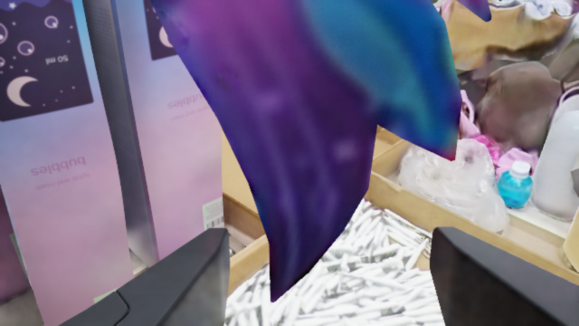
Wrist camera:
Input: Not the pixel distance, the real one: how far is the small blue bottle @ 513,192 from the spot at 205,239?
Output: 735 millimetres
Input: Not the pixel distance, the real one: how far is the spot at 100,254 from the spot at 196,256?
Output: 447 millimetres
Input: Not the pixel distance, the real one: how far is the spot at 67,33 from the spot at 434,141?
Output: 347 millimetres
